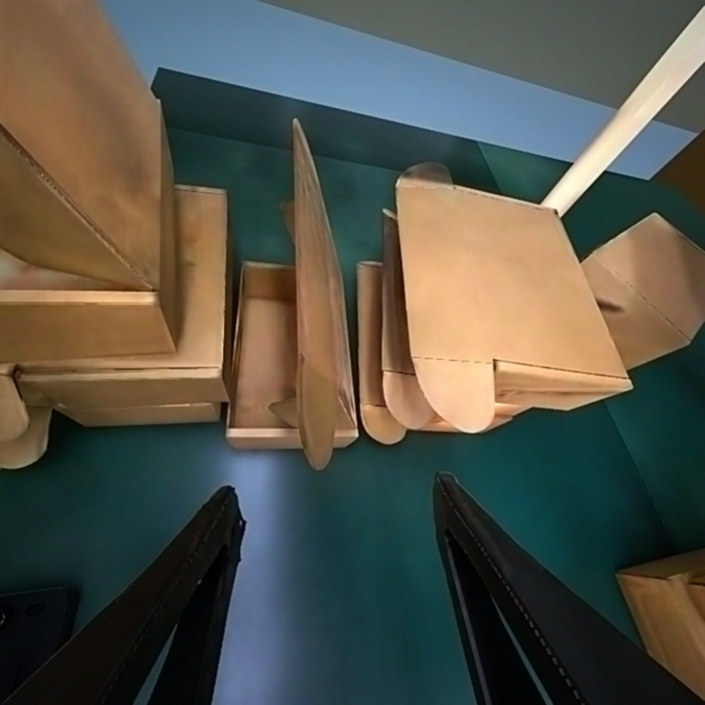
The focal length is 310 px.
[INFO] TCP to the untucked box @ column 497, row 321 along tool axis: 0.135 meters.
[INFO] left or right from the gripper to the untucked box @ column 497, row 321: Right.
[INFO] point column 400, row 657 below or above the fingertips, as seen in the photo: Below.
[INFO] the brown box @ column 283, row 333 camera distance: 0.369 meters.
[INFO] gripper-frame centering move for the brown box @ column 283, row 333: 0.060 meters left, 0.079 meters down.
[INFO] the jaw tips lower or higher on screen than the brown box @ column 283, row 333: Lower.
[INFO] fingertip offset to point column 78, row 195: 0.094 meters left, 0.077 meters up, 0.077 meters forward.
